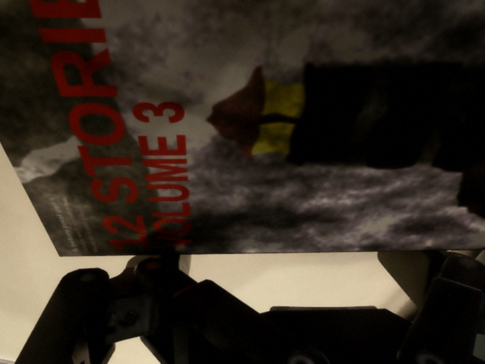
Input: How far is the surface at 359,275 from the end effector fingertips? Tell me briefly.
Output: Around 0.061 m, I'd say.
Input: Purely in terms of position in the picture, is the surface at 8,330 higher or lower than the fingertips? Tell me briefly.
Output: In the picture, the surface at 8,330 appears lower than the fingertips.
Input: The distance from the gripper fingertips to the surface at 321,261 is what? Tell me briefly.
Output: 0.033 m away.
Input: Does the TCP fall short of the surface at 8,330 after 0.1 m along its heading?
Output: no
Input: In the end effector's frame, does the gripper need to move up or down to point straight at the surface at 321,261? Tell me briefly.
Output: You'd move down.
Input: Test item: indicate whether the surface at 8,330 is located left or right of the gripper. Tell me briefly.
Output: My answer: left.
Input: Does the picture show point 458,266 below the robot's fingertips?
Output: Yes.
